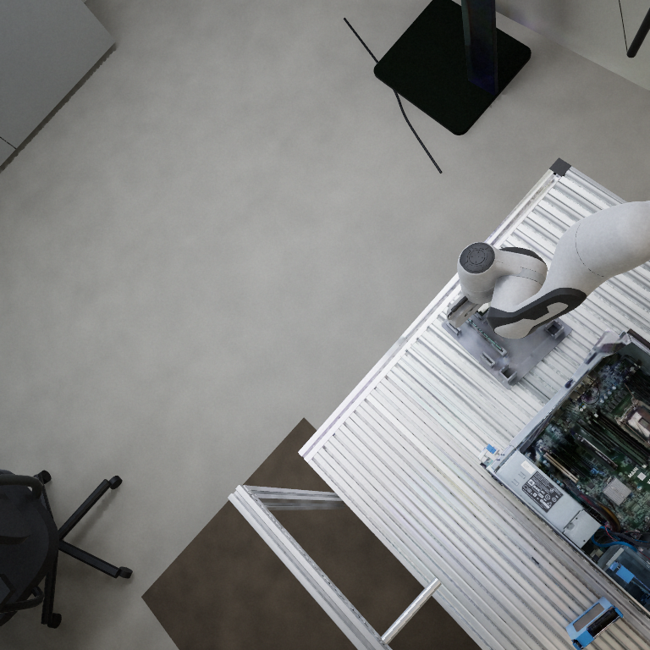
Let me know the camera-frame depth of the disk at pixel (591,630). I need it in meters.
1.17 metres

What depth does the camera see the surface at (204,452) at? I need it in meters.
2.54 metres

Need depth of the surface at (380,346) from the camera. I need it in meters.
2.45 metres

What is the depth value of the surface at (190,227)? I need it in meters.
2.88 metres

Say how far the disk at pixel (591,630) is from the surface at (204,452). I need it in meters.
1.71 metres

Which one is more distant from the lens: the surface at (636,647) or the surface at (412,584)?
the surface at (412,584)

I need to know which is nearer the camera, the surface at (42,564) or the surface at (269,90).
the surface at (42,564)

